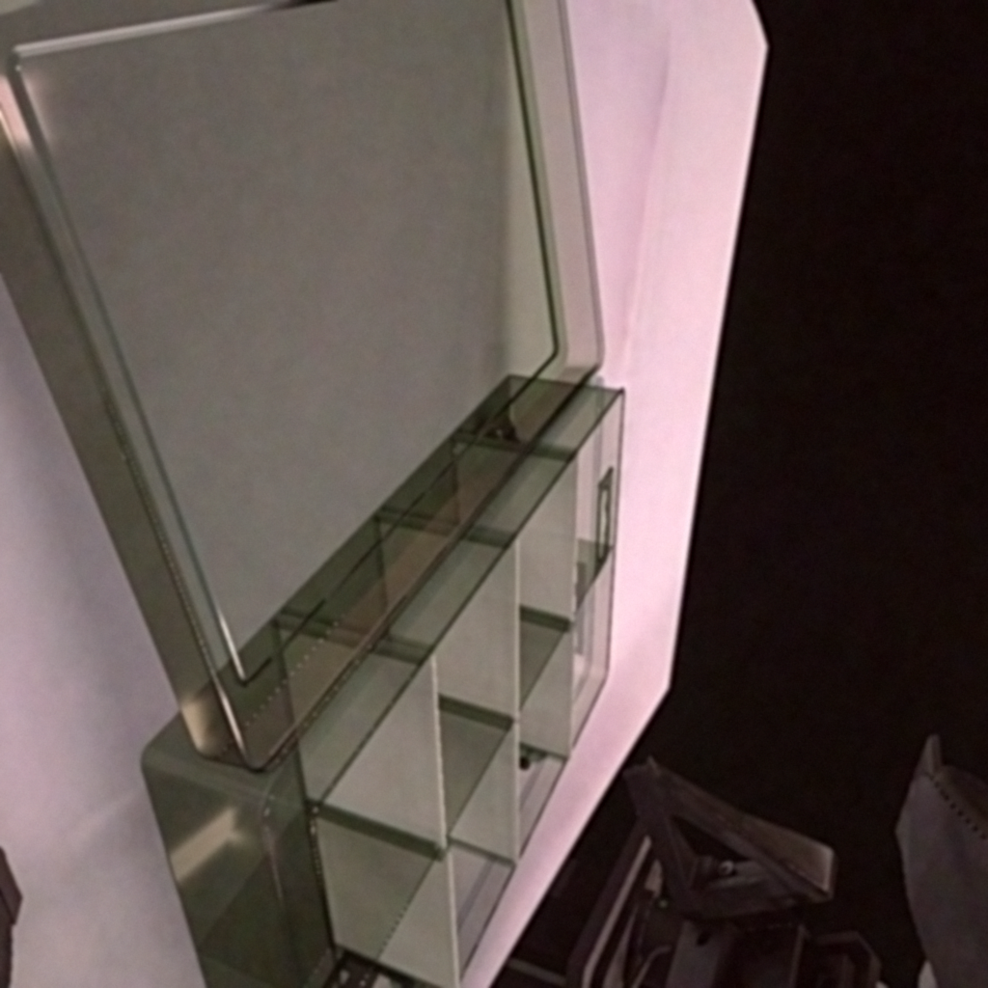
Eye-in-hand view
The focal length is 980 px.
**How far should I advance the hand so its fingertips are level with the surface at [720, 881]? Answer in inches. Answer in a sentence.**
Ignoring sideways offset, the surface at [720, 881] is ahead of the fingertips along the tool axis by 6.1 in.

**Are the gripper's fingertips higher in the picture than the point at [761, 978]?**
Yes.

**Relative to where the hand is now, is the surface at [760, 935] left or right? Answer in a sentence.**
From the hand's current position, the surface at [760, 935] is to the right.

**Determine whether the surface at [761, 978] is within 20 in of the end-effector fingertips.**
Yes.

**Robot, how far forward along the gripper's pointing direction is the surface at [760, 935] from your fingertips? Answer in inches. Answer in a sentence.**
Depth-wise, along the approach, the surface at [760, 935] lies in front of the fingers by 5.6 in.

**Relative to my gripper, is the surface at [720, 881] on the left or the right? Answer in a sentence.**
With respect to the fingers, the surface at [720, 881] is located on the right.

